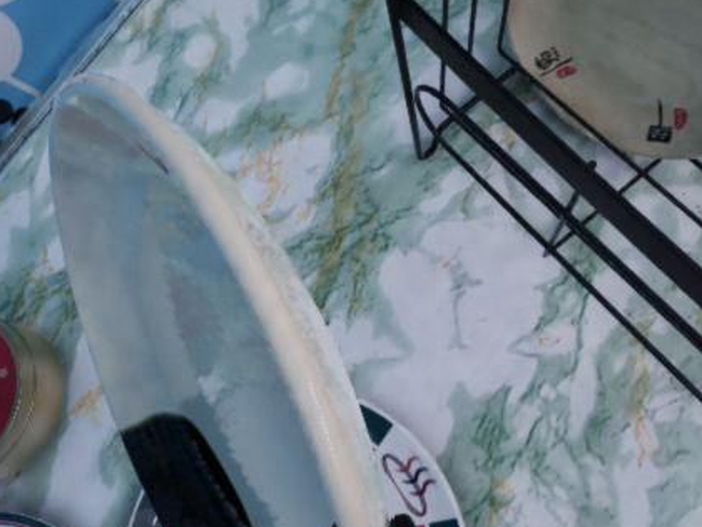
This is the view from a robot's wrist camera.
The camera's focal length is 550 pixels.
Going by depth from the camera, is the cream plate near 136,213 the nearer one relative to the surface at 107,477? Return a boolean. true
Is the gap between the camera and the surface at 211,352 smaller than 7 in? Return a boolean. true
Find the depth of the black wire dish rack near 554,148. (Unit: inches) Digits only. 7.2
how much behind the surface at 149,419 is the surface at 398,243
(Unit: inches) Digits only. 6.1
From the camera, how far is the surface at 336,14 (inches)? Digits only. 15.6
